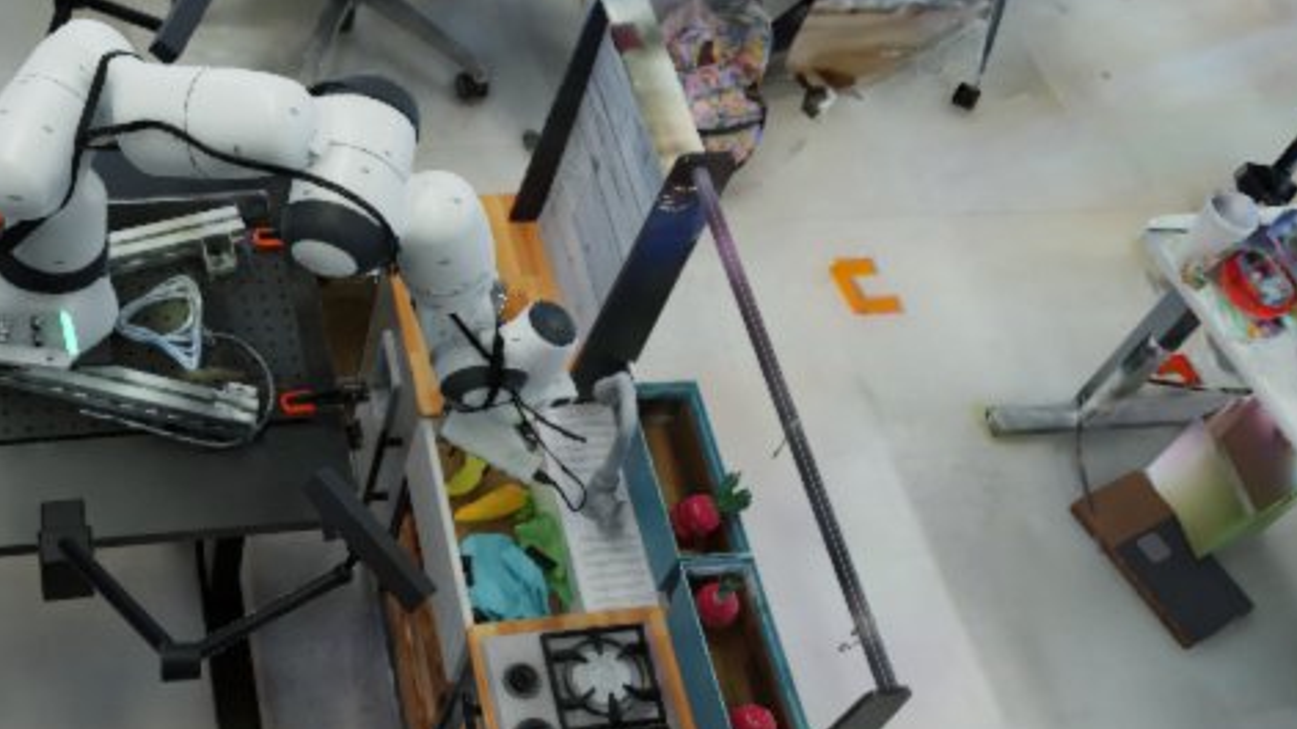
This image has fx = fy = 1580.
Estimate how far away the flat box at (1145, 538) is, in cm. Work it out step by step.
Real size ≈ 33.8 cm
Edges: (1102, 487), (1221, 629)
Size in pixels = √((1221 - 1102)² + (629 - 487)²) = 185 px
Distance from the camera = focal length × real size / size in pixels = 1580 × 33.8 / 185 = 288.7 cm
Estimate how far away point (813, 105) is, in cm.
351.7
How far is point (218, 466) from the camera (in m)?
1.92
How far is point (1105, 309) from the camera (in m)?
3.40
